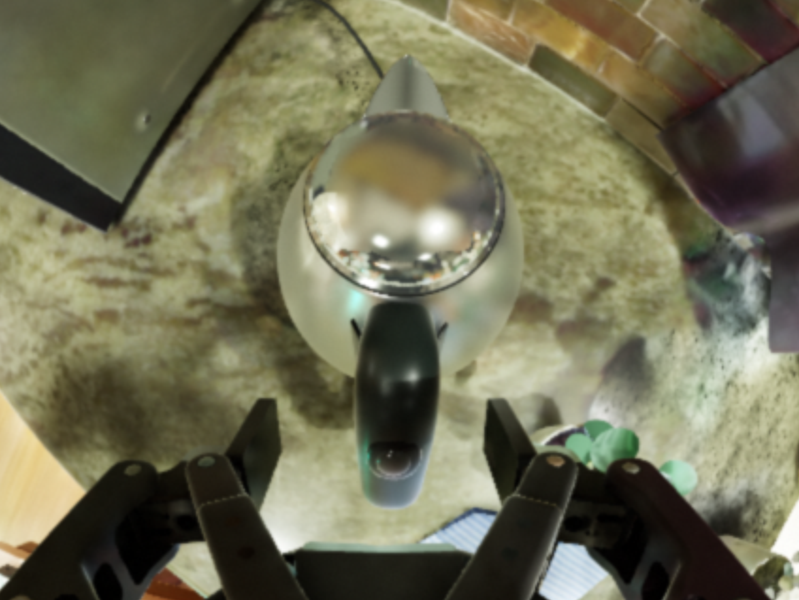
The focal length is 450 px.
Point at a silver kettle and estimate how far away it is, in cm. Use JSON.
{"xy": [434, 293], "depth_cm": 16.9}
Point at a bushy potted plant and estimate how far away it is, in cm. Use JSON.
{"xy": [762, 563], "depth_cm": 27.6}
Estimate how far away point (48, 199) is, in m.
0.285
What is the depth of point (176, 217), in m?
0.397
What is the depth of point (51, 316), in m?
0.392
